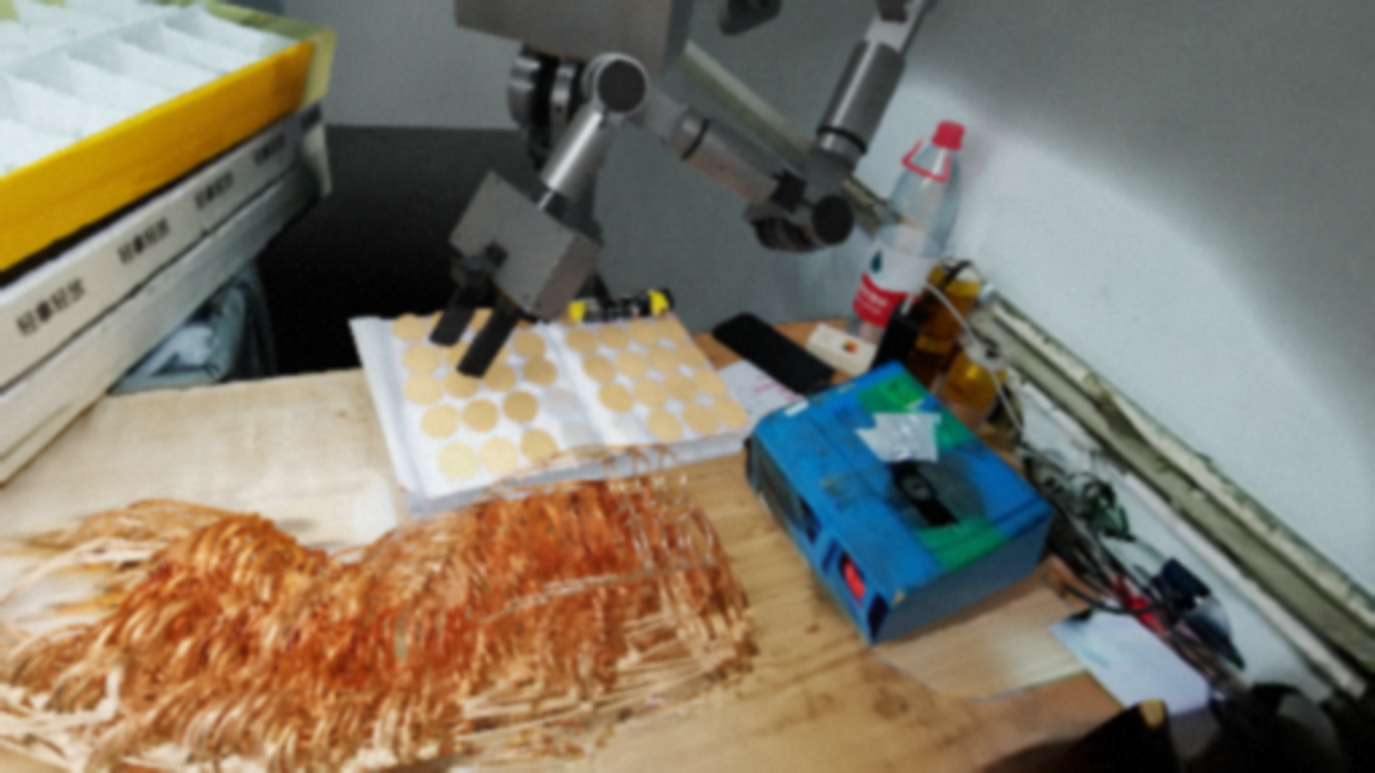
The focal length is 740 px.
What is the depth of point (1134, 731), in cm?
58.2
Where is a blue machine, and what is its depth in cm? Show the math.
Pixel: (852, 503)
Edges: (821, 392), (977, 601)
Size in the image = sqrt((977 - 821)^2 + (601 - 392)^2) = 261 px
Physical size: about 25.3 cm
Depth = focal length * physical size / size in the image = 740 * 25.3 / 261 = 71.7 cm
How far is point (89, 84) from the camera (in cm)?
82.2
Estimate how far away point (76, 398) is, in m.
0.712
